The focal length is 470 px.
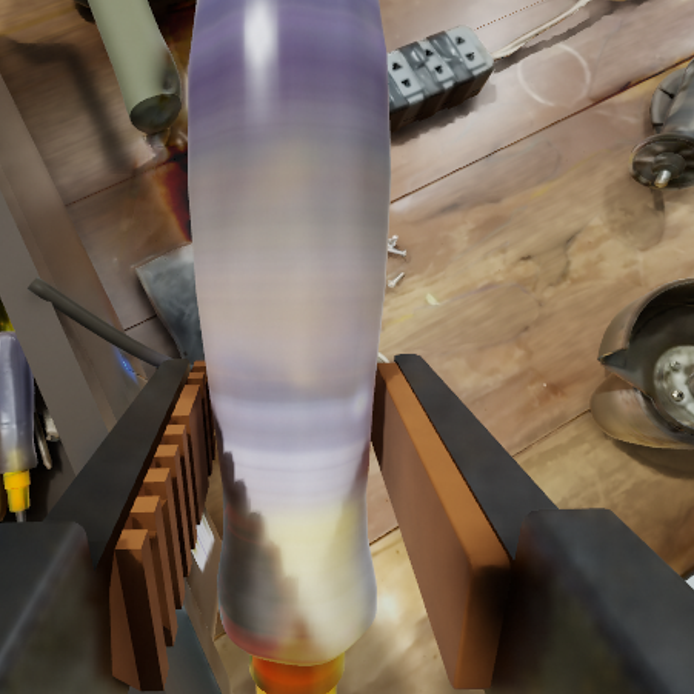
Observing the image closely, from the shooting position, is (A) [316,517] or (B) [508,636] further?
(A) [316,517]

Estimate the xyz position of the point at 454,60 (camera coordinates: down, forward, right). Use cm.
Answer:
(-22.7, 37.8, 7.9)

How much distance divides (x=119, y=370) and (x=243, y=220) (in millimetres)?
216

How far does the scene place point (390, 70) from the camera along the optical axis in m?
0.367

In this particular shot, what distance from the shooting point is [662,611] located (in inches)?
1.12

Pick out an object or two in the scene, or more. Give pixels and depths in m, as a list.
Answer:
- purple screwdriver (11, 373): 0.263 m
- black angle grinder side handle (680, 128): 0.395 m

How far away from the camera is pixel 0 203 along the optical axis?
0.446ft

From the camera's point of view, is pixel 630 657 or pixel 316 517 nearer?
pixel 630 657

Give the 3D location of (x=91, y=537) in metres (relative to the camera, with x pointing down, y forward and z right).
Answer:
(0.015, 0.035, -0.021)

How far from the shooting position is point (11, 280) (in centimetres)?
13.3

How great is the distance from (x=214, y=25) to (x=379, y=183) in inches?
0.99

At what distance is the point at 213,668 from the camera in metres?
0.128

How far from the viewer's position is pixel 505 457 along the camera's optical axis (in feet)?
0.162

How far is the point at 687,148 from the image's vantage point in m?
0.382

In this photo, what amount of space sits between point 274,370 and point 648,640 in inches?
1.49

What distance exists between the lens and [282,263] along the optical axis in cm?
5.0
